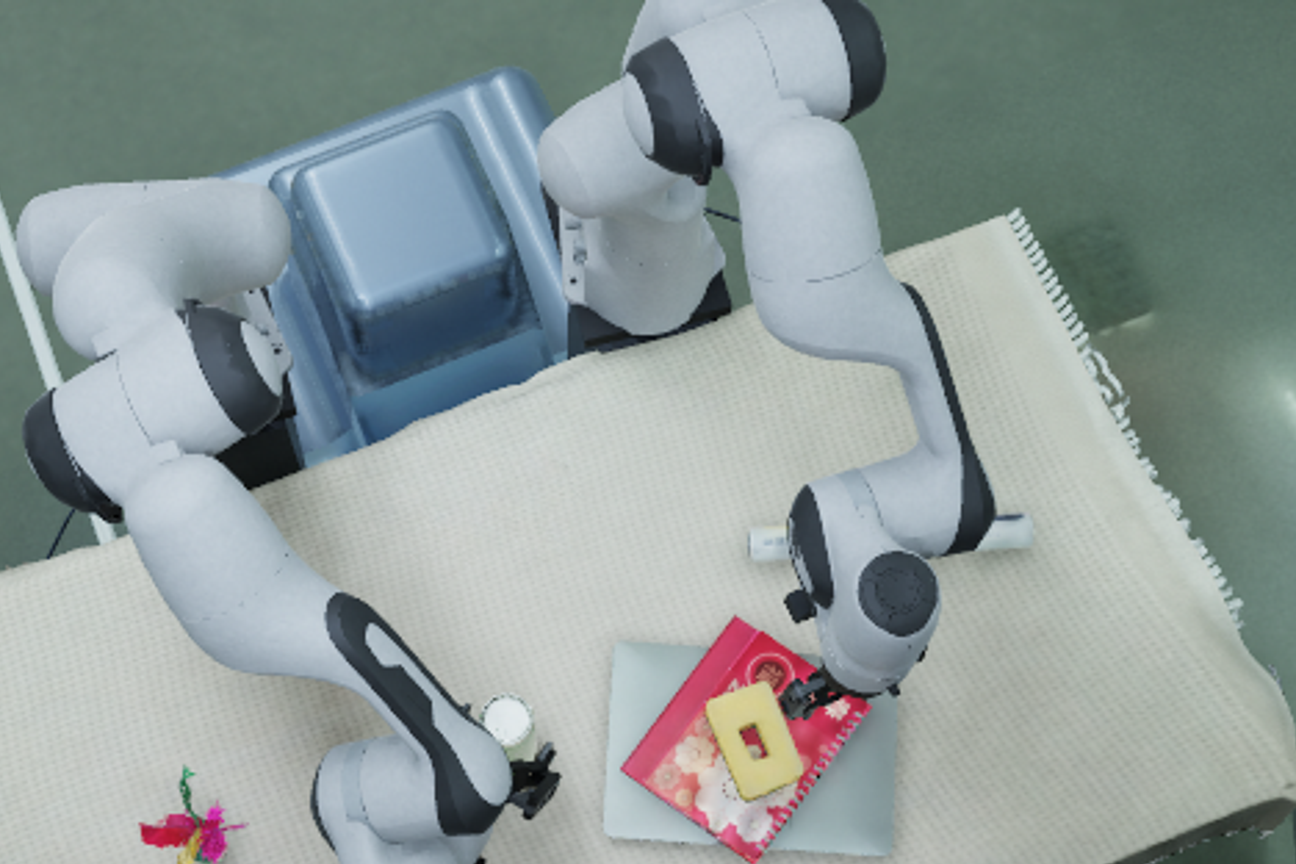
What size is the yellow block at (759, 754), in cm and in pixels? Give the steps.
Physical span: about 11.4 cm
Edge pixels: (734, 691), (775, 791)
Apparent span = sqrt((775 - 734)^2 + (791 - 691)^2) = 108 px
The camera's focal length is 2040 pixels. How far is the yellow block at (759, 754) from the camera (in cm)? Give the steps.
Distance = focal length * physical span / apparent span = 2040 * 11.4 / 108 = 215.3 cm
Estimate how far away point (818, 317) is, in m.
1.638
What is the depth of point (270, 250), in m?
1.911
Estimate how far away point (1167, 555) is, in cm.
224.2
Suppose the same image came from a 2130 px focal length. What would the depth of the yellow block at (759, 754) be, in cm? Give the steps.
Distance = focal length * physical span / apparent span = 2130 * 11.4 / 108 = 224.8 cm
